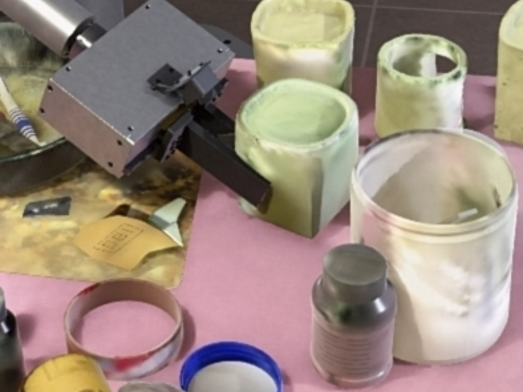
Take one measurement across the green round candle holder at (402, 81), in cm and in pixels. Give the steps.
Actual size ~ 7.1 cm
Edge pixels: (376, 86), (463, 86)
Size in pixels = 463 - 376 = 87 px
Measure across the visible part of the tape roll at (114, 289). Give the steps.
Actual size ~ 8.4 cm
Edge pixels: (63, 329), (182, 329)
Size in pixels = 182 - 63 = 119 px
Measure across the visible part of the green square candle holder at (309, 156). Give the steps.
Actual size ~ 12.0 cm
Edge pixels: (296, 78), (296, 233)
Size in pixels = 233 - 78 = 155 px
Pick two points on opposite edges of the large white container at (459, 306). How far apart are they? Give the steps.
Actual size ~ 16.2 cm
Edge pixels: (434, 129), (434, 365)
Size in pixels = 365 - 129 = 236 px
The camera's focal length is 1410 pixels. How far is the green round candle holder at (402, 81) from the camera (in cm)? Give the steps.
Depth = focal length * actual size / size in pixels = 1410 * 7.1 / 87 = 115.1 cm
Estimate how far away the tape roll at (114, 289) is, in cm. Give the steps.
Depth = focal length * actual size / size in pixels = 1410 * 8.4 / 119 = 99.5 cm
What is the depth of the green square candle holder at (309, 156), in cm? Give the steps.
Depth = focal length * actual size / size in pixels = 1410 * 12.0 / 155 = 109.2 cm
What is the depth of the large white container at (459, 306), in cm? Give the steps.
Depth = focal length * actual size / size in pixels = 1410 * 16.2 / 236 = 96.8 cm
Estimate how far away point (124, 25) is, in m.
1.114
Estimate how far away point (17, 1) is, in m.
1.114
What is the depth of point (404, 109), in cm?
114.8
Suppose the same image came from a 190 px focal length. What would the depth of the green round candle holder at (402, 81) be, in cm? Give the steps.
Depth = focal length * actual size / size in pixels = 190 * 7.1 / 87 = 15.5 cm
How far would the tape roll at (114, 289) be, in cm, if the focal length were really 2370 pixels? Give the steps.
Depth = focal length * actual size / size in pixels = 2370 * 8.4 / 119 = 167.3 cm
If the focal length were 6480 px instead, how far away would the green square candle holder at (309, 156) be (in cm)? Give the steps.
Depth = focal length * actual size / size in pixels = 6480 * 12.0 / 155 = 501.7 cm
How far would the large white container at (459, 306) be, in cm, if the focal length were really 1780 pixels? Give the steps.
Depth = focal length * actual size / size in pixels = 1780 * 16.2 / 236 = 122.2 cm
